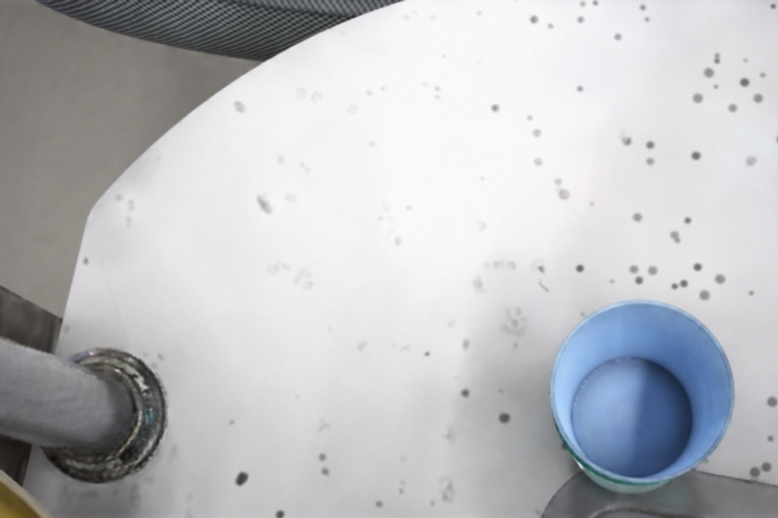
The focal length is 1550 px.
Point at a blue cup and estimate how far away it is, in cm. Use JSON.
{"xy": [655, 405], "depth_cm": 46.6}
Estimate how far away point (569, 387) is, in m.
0.450
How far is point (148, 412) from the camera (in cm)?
50.1
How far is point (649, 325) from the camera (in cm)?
42.9
